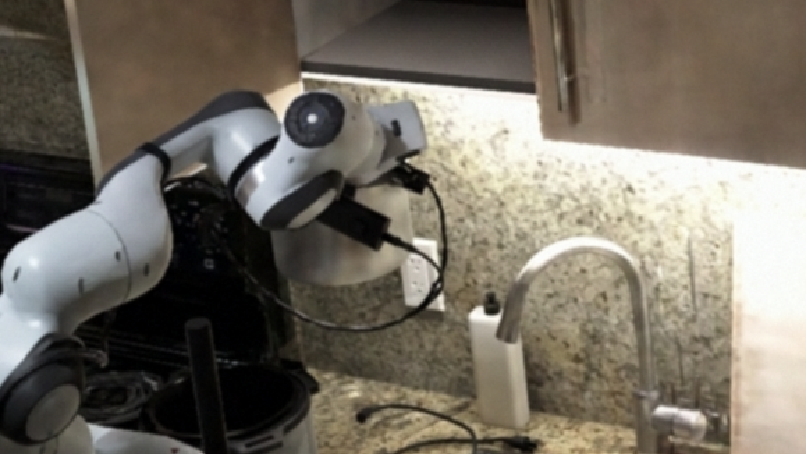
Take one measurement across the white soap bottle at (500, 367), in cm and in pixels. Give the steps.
Real size: about 7.7 cm
Opposite edges: (473, 371), (523, 365)
Apparent size = sqrt((523 - 473)^2 + (371 - 365)^2) = 50 px
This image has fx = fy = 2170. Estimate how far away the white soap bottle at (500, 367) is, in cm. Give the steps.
Distance from the camera = focal length * real size / apparent size = 2170 * 7.7 / 50 = 334.2 cm
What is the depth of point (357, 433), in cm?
328.5
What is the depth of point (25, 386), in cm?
221.4
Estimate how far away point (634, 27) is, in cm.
265.3
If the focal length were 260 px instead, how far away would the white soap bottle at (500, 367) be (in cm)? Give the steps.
Distance from the camera = focal length * real size / apparent size = 260 * 7.7 / 50 = 40.0 cm
